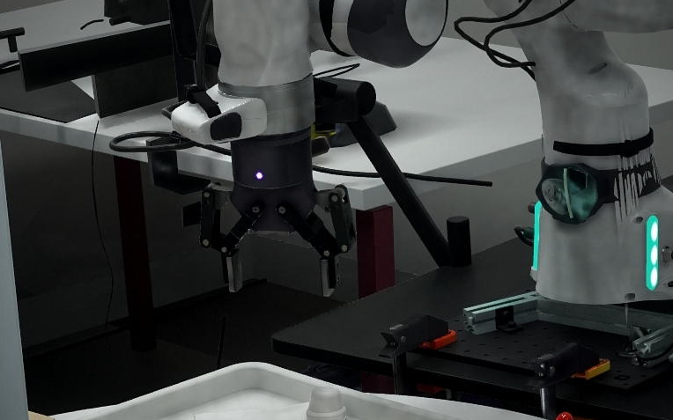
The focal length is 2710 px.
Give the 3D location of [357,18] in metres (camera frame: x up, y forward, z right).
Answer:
(0.173, 2.455, 0.019)

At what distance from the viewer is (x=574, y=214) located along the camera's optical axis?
9.214 feet

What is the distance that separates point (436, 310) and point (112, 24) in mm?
1063

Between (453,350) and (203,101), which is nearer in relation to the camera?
(203,101)

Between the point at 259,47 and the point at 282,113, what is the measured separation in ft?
0.214

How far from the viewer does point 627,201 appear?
2.804 meters

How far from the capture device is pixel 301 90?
2476 millimetres

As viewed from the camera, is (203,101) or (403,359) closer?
(203,101)

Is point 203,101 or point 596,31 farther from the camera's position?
point 596,31

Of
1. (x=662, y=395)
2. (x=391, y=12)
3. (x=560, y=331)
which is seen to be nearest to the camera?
(x=391, y=12)

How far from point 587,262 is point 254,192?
44.9 centimetres

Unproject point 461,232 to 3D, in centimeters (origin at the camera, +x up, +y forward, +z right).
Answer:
(-2.6, 317.9, 14.6)

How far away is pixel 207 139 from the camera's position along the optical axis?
8.049 ft

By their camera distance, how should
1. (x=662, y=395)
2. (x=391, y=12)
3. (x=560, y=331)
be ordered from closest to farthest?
(x=391, y=12)
(x=662, y=395)
(x=560, y=331)

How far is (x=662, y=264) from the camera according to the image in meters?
2.847

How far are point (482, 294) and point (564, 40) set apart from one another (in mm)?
394

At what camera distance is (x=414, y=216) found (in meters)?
3.191

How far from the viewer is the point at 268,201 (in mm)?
2529

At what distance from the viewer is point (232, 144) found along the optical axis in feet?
8.231

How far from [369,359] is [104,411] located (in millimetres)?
322

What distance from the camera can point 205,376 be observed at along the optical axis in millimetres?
2786

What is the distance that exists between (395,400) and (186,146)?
0.416 m

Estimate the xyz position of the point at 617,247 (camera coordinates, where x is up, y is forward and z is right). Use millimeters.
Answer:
(-39, 2812, 292)
